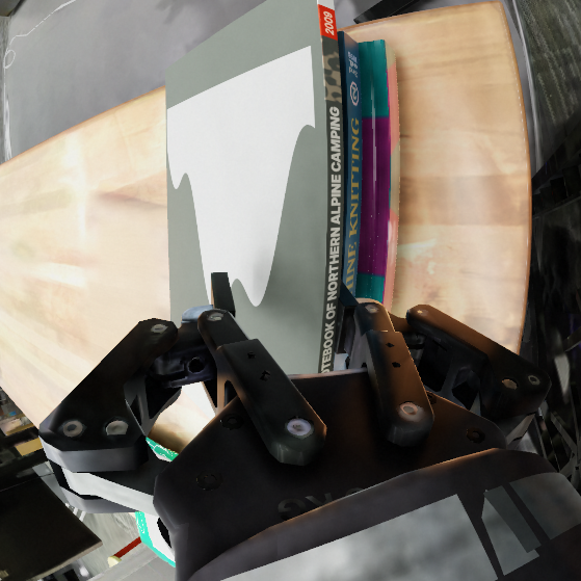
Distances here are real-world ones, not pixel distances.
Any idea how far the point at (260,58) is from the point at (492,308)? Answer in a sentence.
I'd say 7.0 inches.

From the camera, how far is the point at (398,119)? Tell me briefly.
Estimated at 7.9 inches.

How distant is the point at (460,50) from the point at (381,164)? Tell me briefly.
approx 3.3 inches

